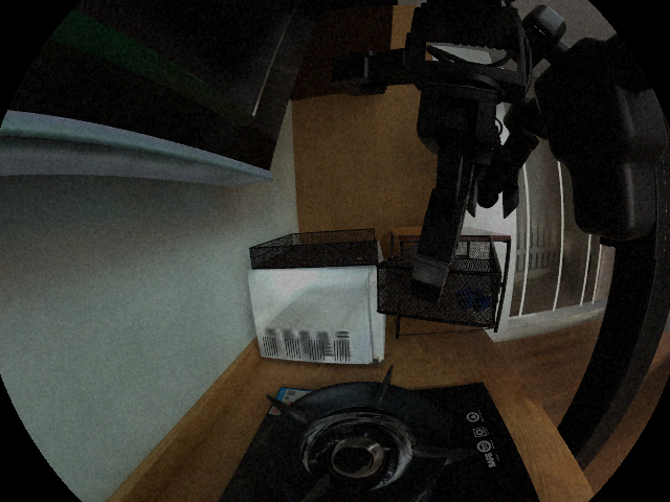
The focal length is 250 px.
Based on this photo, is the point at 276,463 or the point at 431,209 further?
the point at 276,463

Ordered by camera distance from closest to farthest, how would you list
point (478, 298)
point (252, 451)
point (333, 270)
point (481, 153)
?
point (481, 153), point (478, 298), point (252, 451), point (333, 270)

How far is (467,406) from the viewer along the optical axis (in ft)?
1.053

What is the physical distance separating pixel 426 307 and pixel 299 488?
24.8 cm

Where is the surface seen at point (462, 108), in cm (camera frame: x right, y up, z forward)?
(8.8, 9.9, 13.4)

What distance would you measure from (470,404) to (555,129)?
0.561m

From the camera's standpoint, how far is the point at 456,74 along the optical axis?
0.135m

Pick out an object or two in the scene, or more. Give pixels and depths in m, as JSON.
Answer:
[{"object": "white appliance", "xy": [341, 317], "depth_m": 0.481}, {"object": "brown wooden board", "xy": [409, 235], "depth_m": 0.552}, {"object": "black mesh tray", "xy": [314, 256], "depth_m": 0.492}, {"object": "stove fixture", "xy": [429, 450], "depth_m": 0.203}, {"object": "black metal rack", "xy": [500, 305], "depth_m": 0.539}]

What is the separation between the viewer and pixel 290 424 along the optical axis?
0.293 metres

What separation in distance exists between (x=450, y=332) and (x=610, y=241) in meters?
0.483

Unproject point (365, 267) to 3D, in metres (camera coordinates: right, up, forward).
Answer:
(0.059, -0.031, 0.468)

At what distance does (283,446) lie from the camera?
0.251 meters

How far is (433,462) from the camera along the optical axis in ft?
0.638

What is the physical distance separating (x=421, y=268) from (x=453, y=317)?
0.198ft

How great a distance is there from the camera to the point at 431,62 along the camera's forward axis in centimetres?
14.4

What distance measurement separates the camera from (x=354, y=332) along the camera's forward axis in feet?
1.581

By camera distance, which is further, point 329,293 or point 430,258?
point 329,293

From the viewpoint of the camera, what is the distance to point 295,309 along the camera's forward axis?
19.52 inches
